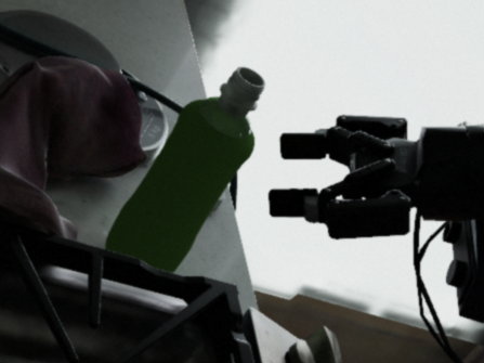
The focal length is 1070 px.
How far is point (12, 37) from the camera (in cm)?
99.7
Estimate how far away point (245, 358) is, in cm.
82.6
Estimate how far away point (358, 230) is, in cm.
77.6
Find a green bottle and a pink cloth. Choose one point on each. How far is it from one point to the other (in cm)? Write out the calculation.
Green bottle: at (170, 210), depth ≈ 85.1 cm
Pink cloth: at (77, 132), depth ≈ 93.6 cm
Difference in the image plane ≈ 11.1 cm
Depth difference = 93.6 − 85.1 = 8.5 cm
Total distance = √(difference in the image plane² + depth difference²) = √(11.1² + 8.5²) = 14.0 cm
